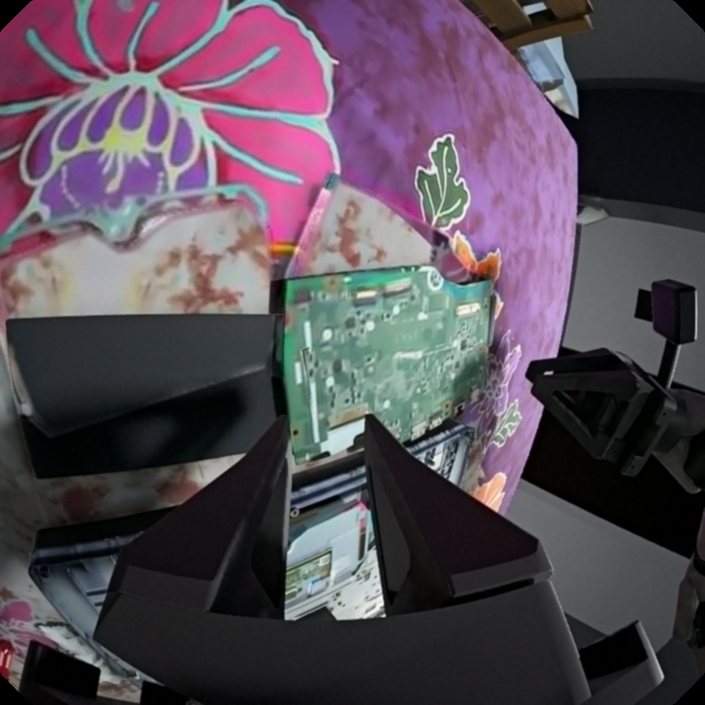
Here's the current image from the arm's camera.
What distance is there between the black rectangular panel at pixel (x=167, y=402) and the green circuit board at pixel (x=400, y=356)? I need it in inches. Approximately 4.8 in.
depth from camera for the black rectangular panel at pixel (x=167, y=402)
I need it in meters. Approximately 0.118 m.
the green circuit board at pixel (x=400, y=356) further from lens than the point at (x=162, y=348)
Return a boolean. True
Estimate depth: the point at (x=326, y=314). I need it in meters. Approximately 0.148 m.
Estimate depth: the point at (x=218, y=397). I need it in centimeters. Approximately 13.2 cm.
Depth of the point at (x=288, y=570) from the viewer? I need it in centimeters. Approximately 14.5 cm.
